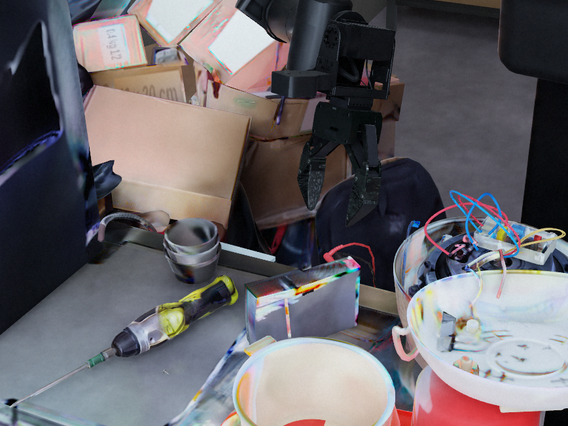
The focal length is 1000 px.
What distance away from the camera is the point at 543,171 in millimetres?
1748

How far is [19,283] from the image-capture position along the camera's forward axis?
58.64 inches

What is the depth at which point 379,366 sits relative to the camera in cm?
121.7

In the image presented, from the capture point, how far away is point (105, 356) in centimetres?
138.4

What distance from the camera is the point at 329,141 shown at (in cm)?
136.5

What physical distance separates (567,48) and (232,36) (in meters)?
0.867

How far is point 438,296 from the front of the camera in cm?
121.1

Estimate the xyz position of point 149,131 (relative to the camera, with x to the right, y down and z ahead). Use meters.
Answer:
(-0.256, -0.156, 1.910)

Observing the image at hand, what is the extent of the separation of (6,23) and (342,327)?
25.00 inches

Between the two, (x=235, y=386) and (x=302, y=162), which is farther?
(x=302, y=162)

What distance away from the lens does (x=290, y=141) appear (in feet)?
7.022

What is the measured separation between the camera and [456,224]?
141.7cm

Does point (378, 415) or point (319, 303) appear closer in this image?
point (378, 415)

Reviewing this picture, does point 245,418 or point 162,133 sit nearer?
point 245,418

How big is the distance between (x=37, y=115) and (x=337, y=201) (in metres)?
0.886

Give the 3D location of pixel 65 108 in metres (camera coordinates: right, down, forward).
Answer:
(-0.326, -0.156, 1.490)

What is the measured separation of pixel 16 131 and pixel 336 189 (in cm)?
93.3

